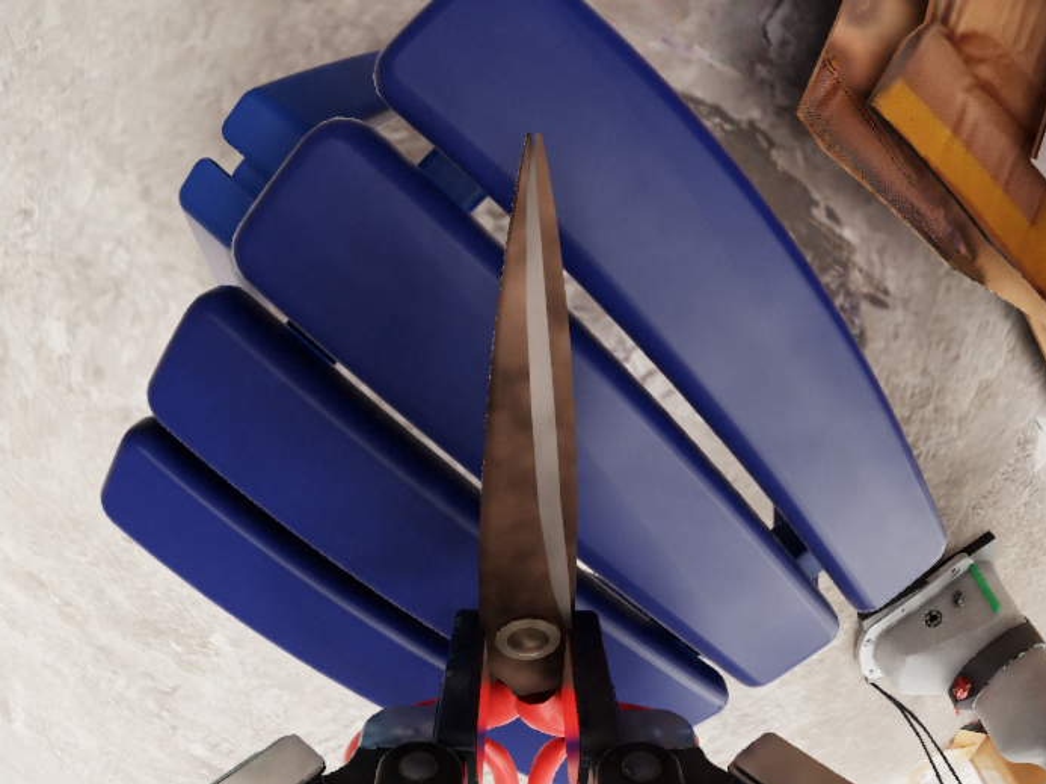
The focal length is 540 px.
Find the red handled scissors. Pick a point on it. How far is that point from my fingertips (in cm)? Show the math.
Where the fingertips would meet: pixel (526, 644), depth ≈ 10.8 cm
Red handled scissors: pixel (515, 624), depth ≈ 9.3 cm
Forward = object depth - fingertip depth = 9.3 - 10.8 = -1.5 cm
Right of the fingertips ≈ -0.2 cm
Down from the fingertips ≈ -1.0 cm
Distance = √(forward² + right² + down²) = √((-1.5)² + (-0.2)² + (-1.0)²) = 1.8 cm
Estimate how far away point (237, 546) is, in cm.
14.3
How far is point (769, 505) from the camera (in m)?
0.439
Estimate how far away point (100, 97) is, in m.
0.267
